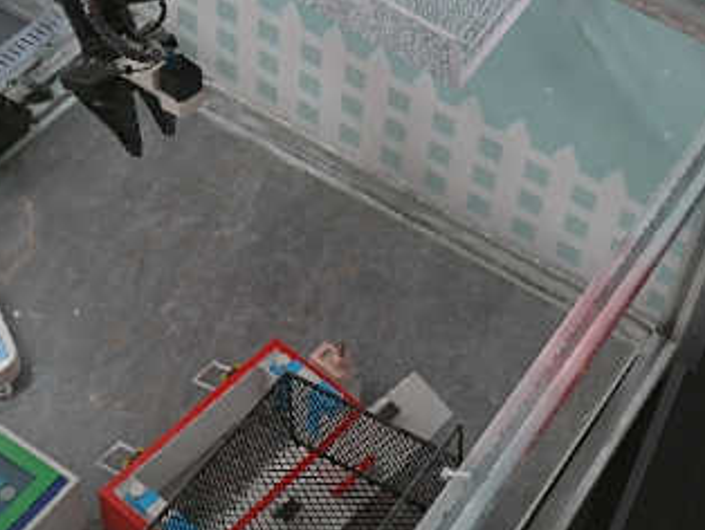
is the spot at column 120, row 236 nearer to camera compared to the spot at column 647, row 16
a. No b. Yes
a
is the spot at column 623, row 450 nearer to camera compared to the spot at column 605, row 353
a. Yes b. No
b
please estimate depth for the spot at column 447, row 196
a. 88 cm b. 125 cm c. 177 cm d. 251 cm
c
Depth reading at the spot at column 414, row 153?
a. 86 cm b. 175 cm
b
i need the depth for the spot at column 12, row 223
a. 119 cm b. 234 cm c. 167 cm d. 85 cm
c
